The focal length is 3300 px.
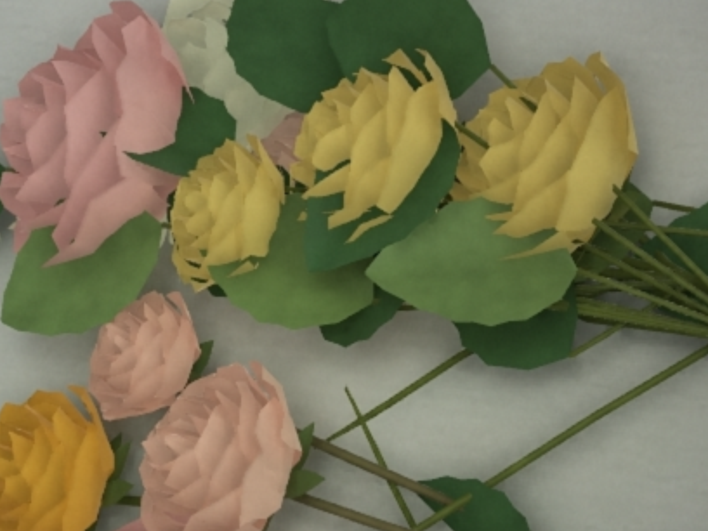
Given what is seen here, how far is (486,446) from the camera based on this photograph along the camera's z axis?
0.97 metres

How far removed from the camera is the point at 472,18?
96.2cm

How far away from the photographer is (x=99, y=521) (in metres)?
1.01

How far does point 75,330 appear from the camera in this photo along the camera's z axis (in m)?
0.99

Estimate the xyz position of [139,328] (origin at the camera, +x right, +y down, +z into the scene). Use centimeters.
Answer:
(-6.3, 1.9, 97.3)

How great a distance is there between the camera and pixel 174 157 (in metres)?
0.99

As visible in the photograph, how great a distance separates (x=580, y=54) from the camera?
0.99m

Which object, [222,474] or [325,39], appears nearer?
[222,474]

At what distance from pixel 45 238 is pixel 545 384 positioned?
0.16 metres

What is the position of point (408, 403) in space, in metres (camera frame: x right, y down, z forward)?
(0.016, 0.041, 0.981)

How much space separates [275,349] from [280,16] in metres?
0.10

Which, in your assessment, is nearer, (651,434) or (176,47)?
(651,434)

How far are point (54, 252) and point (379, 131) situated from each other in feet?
0.38

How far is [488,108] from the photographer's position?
963 mm

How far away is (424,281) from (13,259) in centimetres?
17.2

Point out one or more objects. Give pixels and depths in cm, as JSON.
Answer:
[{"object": "flower spray", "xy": [129, 103], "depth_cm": 98.1}]

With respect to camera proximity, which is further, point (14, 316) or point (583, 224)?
point (14, 316)

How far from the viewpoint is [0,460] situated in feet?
3.22
